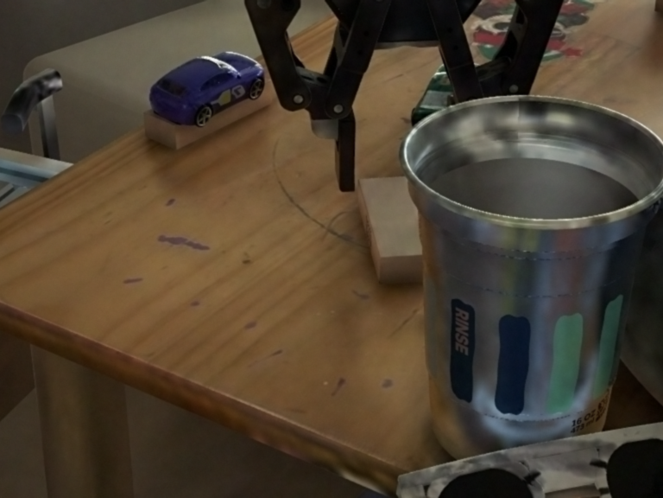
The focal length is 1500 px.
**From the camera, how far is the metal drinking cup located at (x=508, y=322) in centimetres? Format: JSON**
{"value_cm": 52.7}

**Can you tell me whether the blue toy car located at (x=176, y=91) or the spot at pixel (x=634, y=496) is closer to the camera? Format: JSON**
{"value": "spot at pixel (x=634, y=496)"}

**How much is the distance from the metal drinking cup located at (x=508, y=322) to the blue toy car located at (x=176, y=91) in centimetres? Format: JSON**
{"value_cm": 32.1}

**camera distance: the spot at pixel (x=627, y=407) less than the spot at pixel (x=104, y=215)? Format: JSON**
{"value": true}

